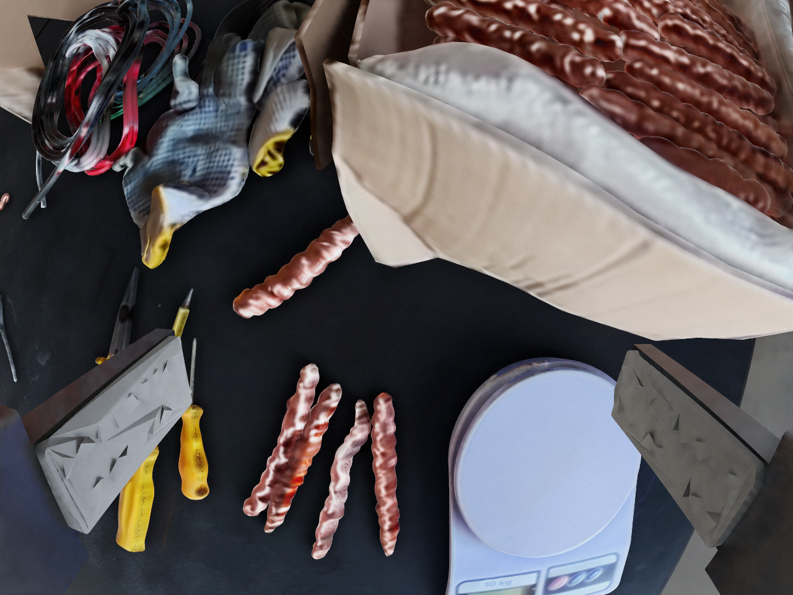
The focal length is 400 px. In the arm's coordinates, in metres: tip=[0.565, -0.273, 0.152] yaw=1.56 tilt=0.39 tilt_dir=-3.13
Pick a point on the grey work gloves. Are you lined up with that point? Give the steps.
Grey work gloves: pixel (199, 144)
Where the gripper would land: (402, 350)
Gap right in the picture ≈ -0.173 m
Gap up in the picture ≈ 0.158 m
Picture right, in the arm's axes = (cos(yaw), sin(yaw)) = (cos(1.56), sin(1.56)) = (0.011, 1.000)
Picture up, in the arm's axes = (-sin(yaw), cos(yaw)) = (-1.000, 0.011)
Move = gap right × picture right + gap up × picture up = -0.173 × (0.011, 1.000) + 0.158 × (-1.000, 0.011) = (-0.160, -0.171) m
New position = tip + move = (0.565, -0.273) + (-0.160, -0.171) = (0.405, -0.444) m
Distance to move = √((-0.160)² + (-0.171)²) = 0.234 m
Lined up (within 0.02 m)? 0.234 ≥ 0.02, so no
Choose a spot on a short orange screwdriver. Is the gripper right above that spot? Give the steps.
Short orange screwdriver: pixel (189, 465)
Where the gripper would land: (402, 350)
Gap right in the picture ≈ -0.156 m
Gap up in the picture ≈ -0.097 m
Picture right, in the arm's axes = (cos(yaw), sin(yaw)) = (cos(1.56), sin(1.56)) = (0.011, 1.000)
Picture up, in the arm's axes = (-sin(yaw), cos(yaw)) = (-1.000, 0.011)
Move = gap right × picture right + gap up × picture up = -0.156 × (0.011, 1.000) + (-0.097) × (-1.000, 0.011) = (0.095, -0.157) m
New position = tip + move = (0.565, -0.273) + (0.095, -0.157) = (0.660, -0.430) m
Distance to move = √(0.095² + (-0.157)²) = 0.184 m
Lined up (within 0.02 m)? 0.184 ≥ 0.02, so no
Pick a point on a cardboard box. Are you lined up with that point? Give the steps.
Cardboard box: pixel (622, 229)
Where the gripper would land: (402, 350)
Gap right in the picture ≈ 0.069 m
Gap up in the picture ≈ 0.043 m
Picture right, in the arm's axes = (cos(yaw), sin(yaw)) = (cos(1.56), sin(1.56)) = (0.011, 1.000)
Picture up, in the arm's axes = (-sin(yaw), cos(yaw)) = (-1.000, 0.011)
Move = gap right × picture right + gap up × picture up = 0.069 × (0.011, 1.000) + 0.043 × (-1.000, 0.011) = (-0.042, 0.069) m
New position = tip + move = (0.565, -0.273) + (-0.042, 0.069) = (0.523, -0.204) m
Distance to move = √((-0.042)² + 0.069²) = 0.081 m
Lined up (within 0.02 m)? 0.081 ≥ 0.02, so no
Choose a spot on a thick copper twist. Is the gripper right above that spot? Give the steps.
Thick copper twist: pixel (272, 288)
Where the gripper would land: (402, 350)
Gap right in the picture ≈ -0.090 m
Gap up in the picture ≈ 0.039 m
Picture right, in the arm's axes = (cos(yaw), sin(yaw)) = (cos(1.56), sin(1.56)) = (0.011, 1.000)
Picture up, in the arm's axes = (-sin(yaw), cos(yaw)) = (-1.000, 0.011)
Move = gap right × picture right + gap up × picture up = -0.090 × (0.011, 1.000) + 0.039 × (-1.000, 0.011) = (-0.040, -0.090) m
New position = tip + move = (0.565, -0.273) + (-0.040, -0.090) = (0.525, -0.363) m
Distance to move = √((-0.040)² + (-0.090)²) = 0.098 m
Lined up (within 0.02 m)? 0.098 ≥ 0.02, so no
